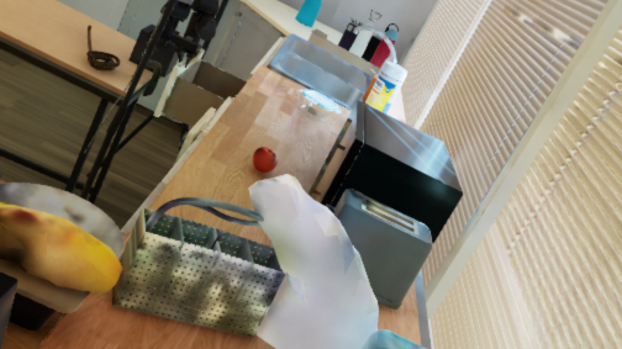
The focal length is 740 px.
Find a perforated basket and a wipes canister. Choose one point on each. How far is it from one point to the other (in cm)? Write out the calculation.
Perforated basket: pixel (227, 281), depth ≈ 122.0 cm
Wipes canister: pixel (395, 80), depth ≈ 308.9 cm
Gap across the image ≈ 70.0 cm
Depth gap = 308.9 - 122.0 = 186.9 cm
Distance = √(gap across the image² + depth gap²) = √(70.0² + 186.9²) = 199.6 cm
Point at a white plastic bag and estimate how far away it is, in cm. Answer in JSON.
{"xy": [310, 237], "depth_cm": 122.5}
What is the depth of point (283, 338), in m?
1.278
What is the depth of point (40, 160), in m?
3.393
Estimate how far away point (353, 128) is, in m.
1.891
